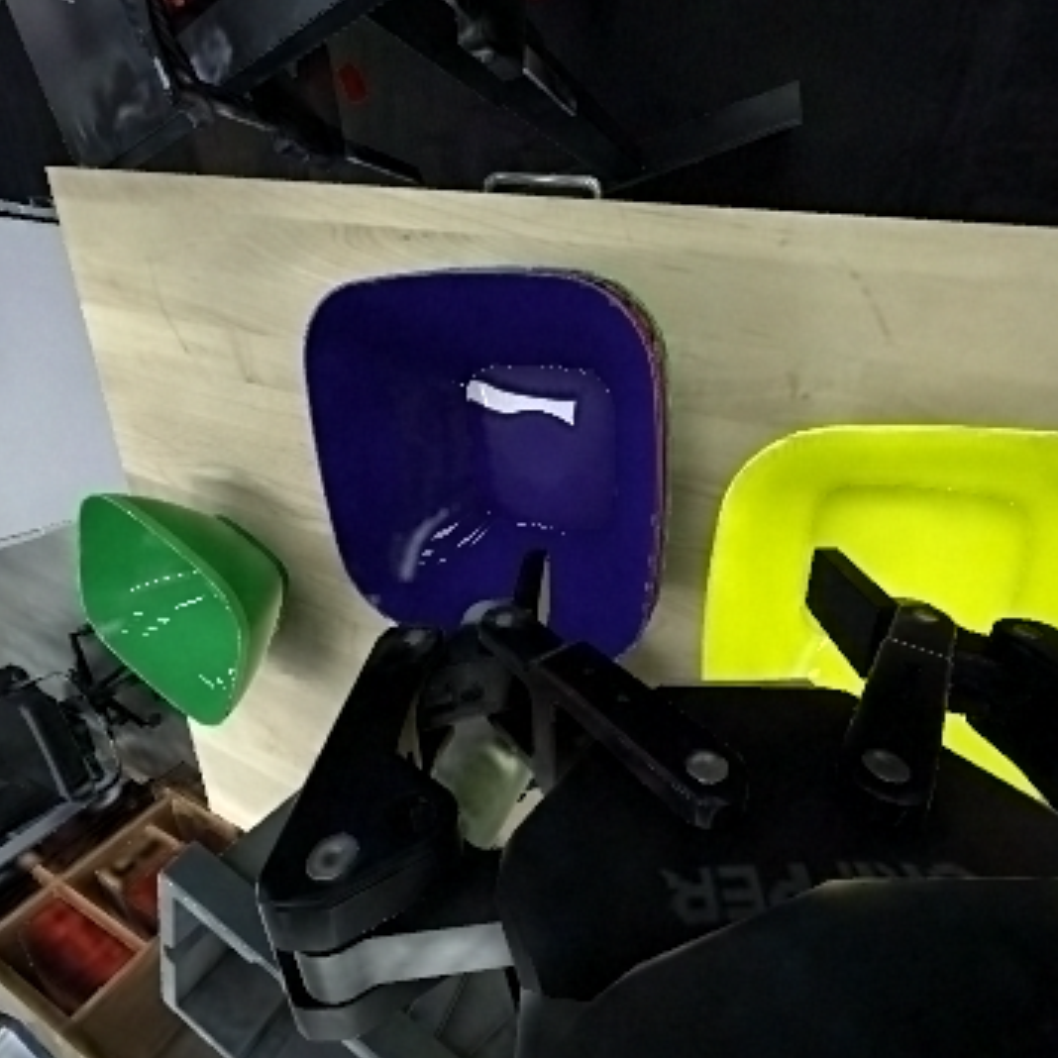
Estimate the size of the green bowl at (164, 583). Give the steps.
Real size ≈ 20.2 cm
Opposite edges: (77, 511), (262, 659)
Apparent size = √((262 - 77)² + (659 - 511)²) = 237 px
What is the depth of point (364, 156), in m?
0.490
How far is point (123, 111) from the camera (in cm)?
41.3
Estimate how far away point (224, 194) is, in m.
0.373
